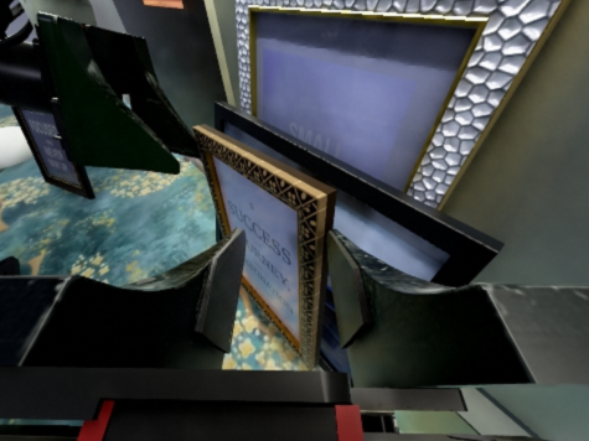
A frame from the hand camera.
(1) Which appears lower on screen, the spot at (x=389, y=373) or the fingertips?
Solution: the spot at (x=389, y=373)
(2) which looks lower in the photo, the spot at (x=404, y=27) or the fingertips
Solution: the fingertips
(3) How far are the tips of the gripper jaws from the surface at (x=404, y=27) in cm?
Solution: 13.6 cm
